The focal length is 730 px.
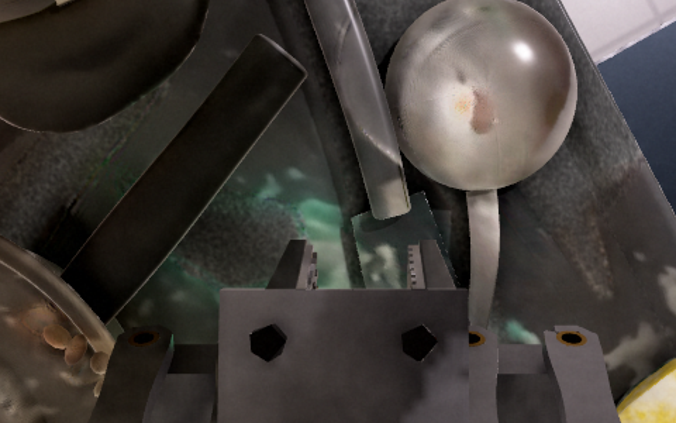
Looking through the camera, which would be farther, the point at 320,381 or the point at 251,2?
the point at 251,2

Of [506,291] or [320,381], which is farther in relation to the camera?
[506,291]

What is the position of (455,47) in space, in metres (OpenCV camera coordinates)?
(0.049, -0.069, 0.304)

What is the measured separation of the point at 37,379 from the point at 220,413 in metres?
0.23

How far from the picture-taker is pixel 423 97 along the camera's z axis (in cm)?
31.0

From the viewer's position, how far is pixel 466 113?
0.30 m

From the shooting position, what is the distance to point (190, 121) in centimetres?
28.1

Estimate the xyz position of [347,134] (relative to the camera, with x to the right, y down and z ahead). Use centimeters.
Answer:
(0.4, -3.6, 34.0)

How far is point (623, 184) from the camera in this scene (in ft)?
1.09

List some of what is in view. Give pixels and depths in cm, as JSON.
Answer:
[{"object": "steel ladle", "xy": [451, 105], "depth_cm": 30.5}, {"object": "kitchen utensil", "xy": [268, 90], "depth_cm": 27.4}]

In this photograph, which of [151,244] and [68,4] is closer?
[68,4]

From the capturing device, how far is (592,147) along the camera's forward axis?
332 millimetres

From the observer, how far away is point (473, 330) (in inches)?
5.84

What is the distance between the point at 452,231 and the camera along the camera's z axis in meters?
0.34

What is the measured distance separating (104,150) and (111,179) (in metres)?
0.01

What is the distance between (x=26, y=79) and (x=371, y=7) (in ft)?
0.58

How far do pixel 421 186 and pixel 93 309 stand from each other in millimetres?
151

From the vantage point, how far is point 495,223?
329 mm
